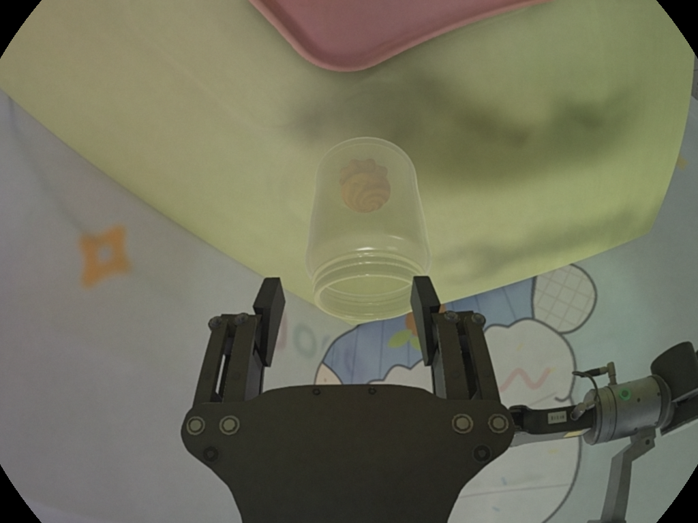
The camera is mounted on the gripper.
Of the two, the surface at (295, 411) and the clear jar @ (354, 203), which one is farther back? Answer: clear jar @ (354, 203)
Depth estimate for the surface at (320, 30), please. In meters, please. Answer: 0.130
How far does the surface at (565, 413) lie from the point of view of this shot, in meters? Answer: 0.171
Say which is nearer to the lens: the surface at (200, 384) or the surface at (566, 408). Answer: surface at (200, 384)
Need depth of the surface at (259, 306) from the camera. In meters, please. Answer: 0.104
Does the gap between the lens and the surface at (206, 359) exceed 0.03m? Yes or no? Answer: Yes.
